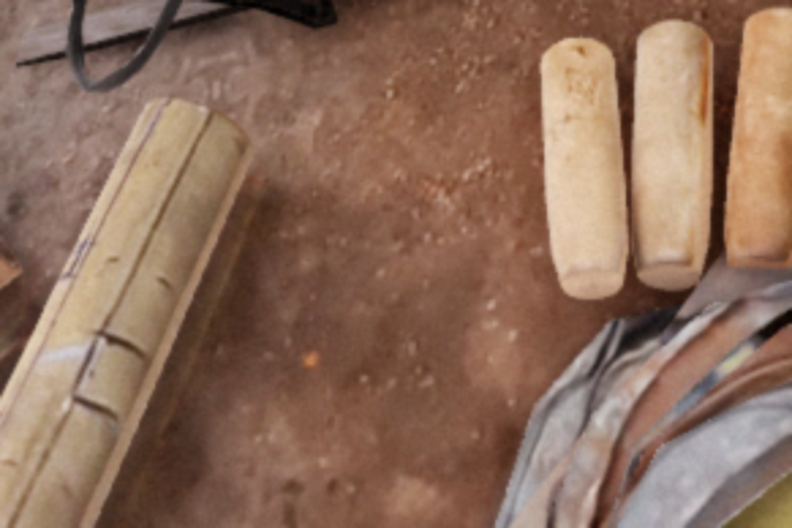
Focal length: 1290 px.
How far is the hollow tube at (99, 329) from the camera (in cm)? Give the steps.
Actual span ≈ 5.3 cm
Endpoints: (46, 303), (165, 361)
Apparent span = √((165 - 46)² + (361 - 303)²) = 132 px
Depth = focal length · actual span / apparent span = 1290 · 5.3 / 132 = 51.8 cm
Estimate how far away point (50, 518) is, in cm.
47.4
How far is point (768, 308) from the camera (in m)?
0.467
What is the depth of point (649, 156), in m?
0.493
